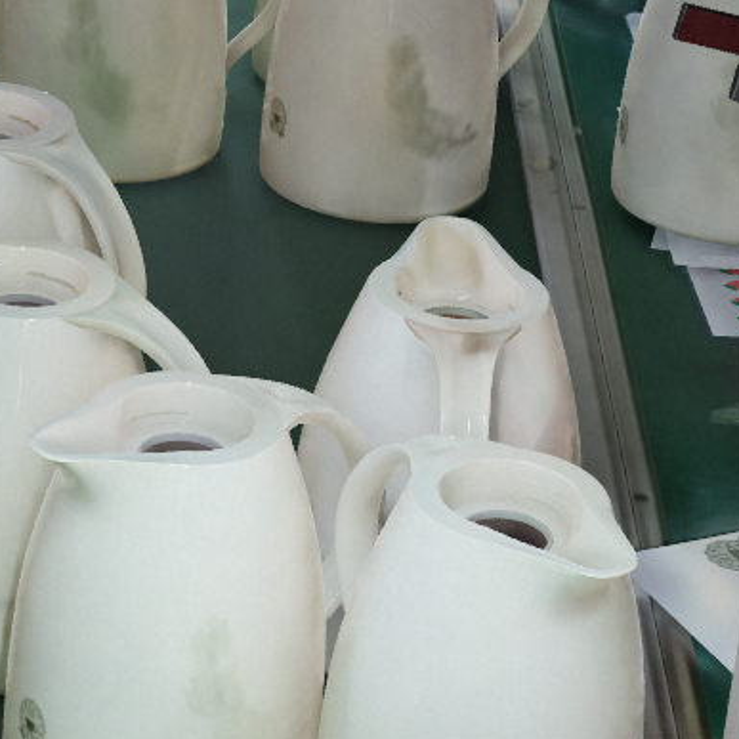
* **sensor-to-surface at (x=128, y=533) distance:** 1.65 m.
* **depth at the surface at (x=510, y=558):** 1.61 m.
* **the closed white pitcher located at (x=403, y=107) distance from the surface at (x=663, y=172):** 0.17 m.
* **the closed white pitcher located at (x=403, y=107) observed depth:** 2.30 m.
* **viewer distance to the surface at (x=226, y=579):** 1.66 m.
* **the surface at (x=191, y=163) distance to camera:** 2.38 m.
* **the surface at (x=663, y=172) range from camera:** 2.33 m.
* **depth reading for the surface at (x=650, y=140):** 2.34 m.
